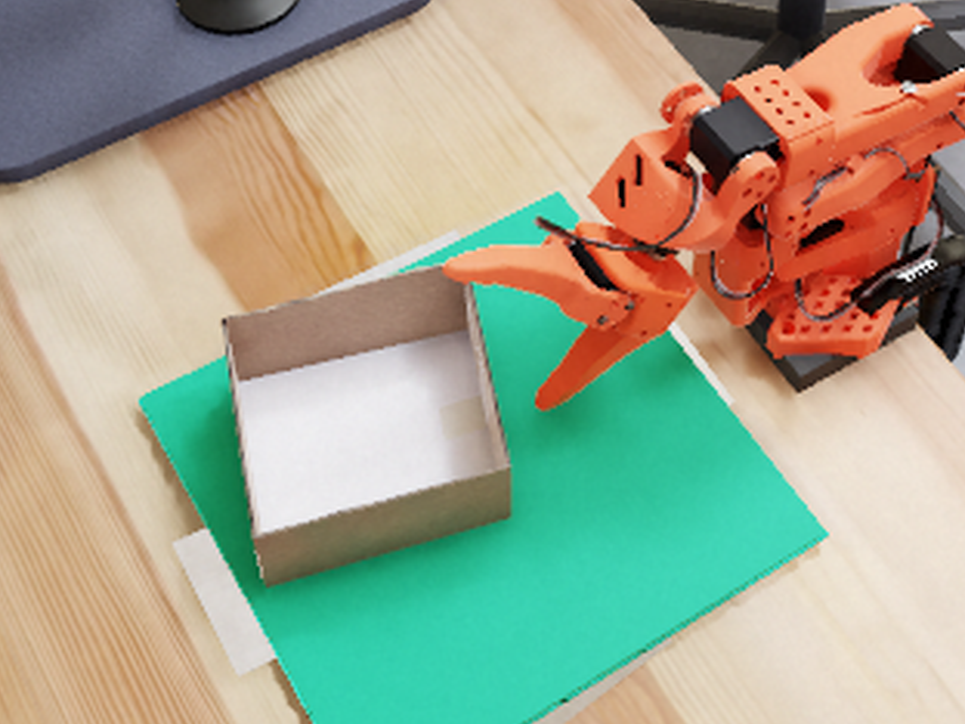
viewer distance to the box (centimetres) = 85.3
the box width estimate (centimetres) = 13.0
